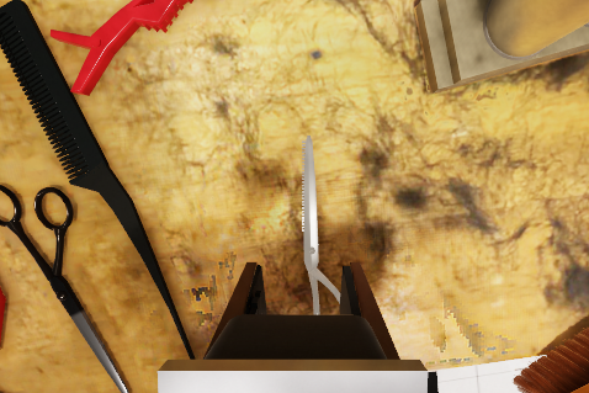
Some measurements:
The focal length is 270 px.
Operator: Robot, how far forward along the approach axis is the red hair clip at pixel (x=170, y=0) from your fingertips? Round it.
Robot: The red hair clip at pixel (x=170, y=0): 10cm.
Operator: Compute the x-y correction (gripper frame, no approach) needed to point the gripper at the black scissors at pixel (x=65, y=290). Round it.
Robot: You'd move 15cm left and 4cm down.
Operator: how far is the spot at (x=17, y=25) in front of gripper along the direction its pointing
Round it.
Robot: Around 10cm to go.
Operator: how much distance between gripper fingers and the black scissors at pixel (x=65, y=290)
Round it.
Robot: 16cm.
